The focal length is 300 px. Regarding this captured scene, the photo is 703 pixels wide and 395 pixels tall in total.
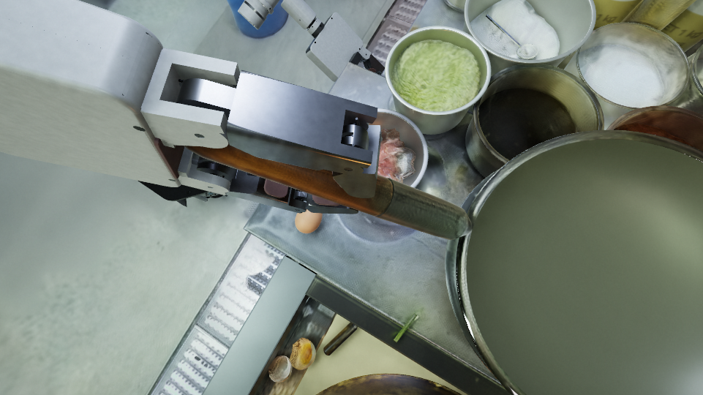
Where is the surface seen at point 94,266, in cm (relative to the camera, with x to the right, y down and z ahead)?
(-120.0, 32.1, 136.7)

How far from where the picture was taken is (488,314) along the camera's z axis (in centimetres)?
30.4

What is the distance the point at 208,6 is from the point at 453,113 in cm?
184.7

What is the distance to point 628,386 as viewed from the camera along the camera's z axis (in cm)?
28.9

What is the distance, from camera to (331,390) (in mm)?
482

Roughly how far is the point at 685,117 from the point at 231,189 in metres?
0.611

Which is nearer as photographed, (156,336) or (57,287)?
(156,336)

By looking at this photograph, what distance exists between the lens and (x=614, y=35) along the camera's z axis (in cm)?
50.1

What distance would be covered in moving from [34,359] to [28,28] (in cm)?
189.0

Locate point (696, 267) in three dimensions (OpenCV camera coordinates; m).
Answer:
(0.341, 0.069, 0.304)

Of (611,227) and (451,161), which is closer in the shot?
(611,227)

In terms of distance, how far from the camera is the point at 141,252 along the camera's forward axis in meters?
1.368

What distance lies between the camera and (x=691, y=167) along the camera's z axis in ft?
0.967

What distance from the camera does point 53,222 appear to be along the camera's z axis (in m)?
1.434

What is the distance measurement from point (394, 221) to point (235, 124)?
162 millimetres

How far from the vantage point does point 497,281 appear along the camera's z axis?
0.321 meters

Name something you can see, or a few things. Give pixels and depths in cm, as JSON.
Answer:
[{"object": "dark cylinder", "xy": [334, 342], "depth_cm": 48.8}, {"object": "eggshell", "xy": [277, 372], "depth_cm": 50.1}]

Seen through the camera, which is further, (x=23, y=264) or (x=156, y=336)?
(x=23, y=264)
